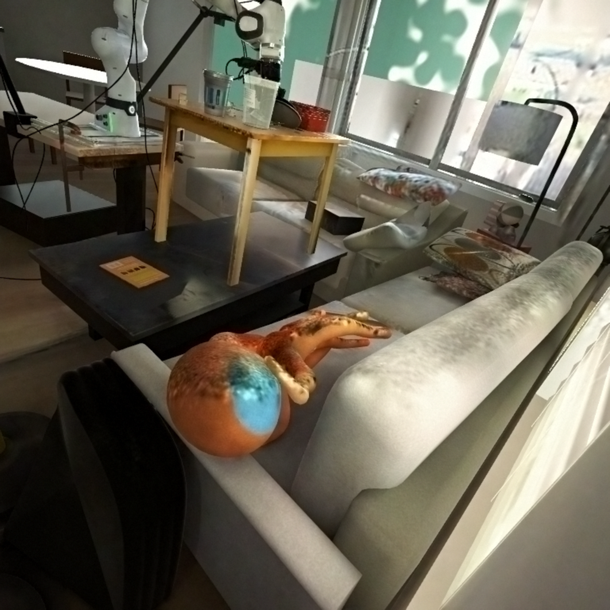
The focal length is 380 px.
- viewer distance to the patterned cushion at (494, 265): 1.80 m.
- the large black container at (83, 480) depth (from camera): 0.73 m.
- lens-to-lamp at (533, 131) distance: 1.94 m.
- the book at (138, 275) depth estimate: 1.31 m.
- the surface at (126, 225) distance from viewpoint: 1.85 m.
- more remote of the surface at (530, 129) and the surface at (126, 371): The surface at (530, 129).
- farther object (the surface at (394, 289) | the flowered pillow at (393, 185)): The flowered pillow at (393, 185).
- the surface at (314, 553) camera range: 0.53 m.
